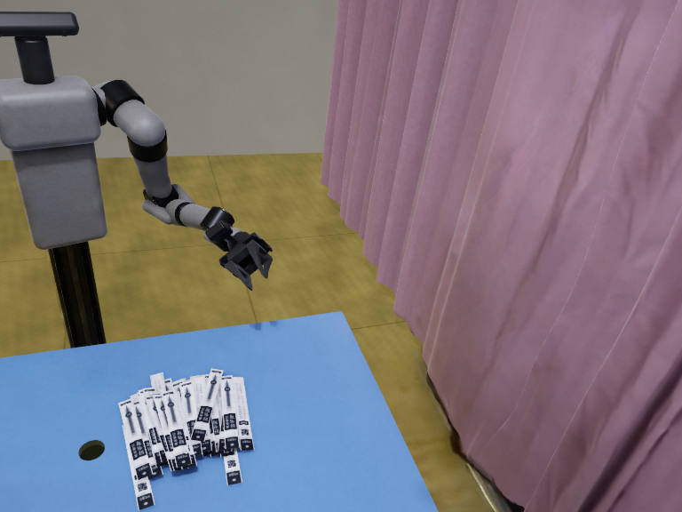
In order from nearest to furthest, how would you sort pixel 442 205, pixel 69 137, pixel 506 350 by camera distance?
1. pixel 69 137
2. pixel 506 350
3. pixel 442 205

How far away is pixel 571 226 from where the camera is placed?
1480 mm

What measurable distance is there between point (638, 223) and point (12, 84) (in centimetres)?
143.7

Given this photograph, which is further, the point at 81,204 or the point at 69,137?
the point at 81,204

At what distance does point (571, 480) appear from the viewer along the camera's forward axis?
1.585 meters

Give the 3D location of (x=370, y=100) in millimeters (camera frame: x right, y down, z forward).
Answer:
(150, -764, 2693)

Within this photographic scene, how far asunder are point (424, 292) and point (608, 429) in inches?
41.09

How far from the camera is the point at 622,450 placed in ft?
4.531

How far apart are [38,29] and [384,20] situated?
1.682 metres

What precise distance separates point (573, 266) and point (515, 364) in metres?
0.426

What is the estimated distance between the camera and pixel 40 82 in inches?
47.31

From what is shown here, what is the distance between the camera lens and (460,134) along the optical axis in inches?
78.62

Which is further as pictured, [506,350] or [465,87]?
[465,87]

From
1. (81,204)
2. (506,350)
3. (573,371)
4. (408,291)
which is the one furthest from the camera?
(408,291)

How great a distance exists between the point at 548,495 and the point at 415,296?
0.996 meters

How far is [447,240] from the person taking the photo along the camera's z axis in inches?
85.48

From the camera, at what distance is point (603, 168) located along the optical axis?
1.365 metres

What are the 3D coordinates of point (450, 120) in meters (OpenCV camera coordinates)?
(0.408, -0.500, 2.002)

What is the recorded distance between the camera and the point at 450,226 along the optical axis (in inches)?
84.05

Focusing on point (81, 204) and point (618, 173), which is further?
point (81, 204)

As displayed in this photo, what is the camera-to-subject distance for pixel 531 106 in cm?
158.6

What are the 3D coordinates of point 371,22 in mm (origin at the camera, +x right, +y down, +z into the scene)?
(147, -1096, 2566)

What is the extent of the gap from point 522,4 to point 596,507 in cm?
143.9
